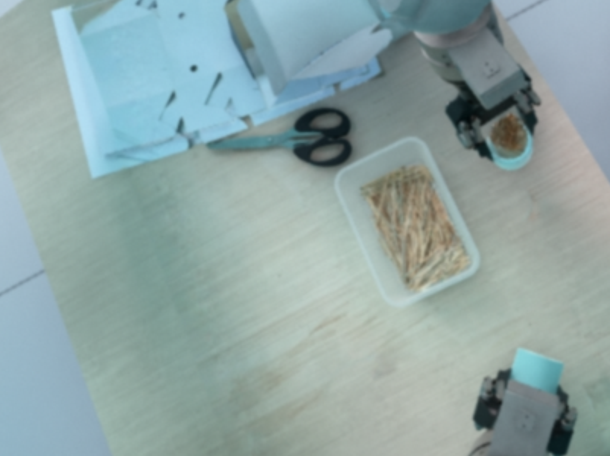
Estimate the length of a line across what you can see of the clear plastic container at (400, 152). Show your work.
Actual size ~ 17.9 cm
Opposite edges: (372, 153), (438, 290)
Size in the image = sqrt((438 - 372)**2 + (290 - 153)**2) = 152 px
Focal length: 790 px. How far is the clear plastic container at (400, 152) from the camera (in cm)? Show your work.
Depth = focal length * actual size / size in the image = 790 * 17.9 / 152 = 93.0 cm
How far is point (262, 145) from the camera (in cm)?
104.9
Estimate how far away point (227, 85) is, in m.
1.079
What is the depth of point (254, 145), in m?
1.051
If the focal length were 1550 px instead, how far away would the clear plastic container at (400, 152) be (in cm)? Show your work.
Depth = focal length * actual size / size in the image = 1550 * 17.9 / 152 = 182.5 cm
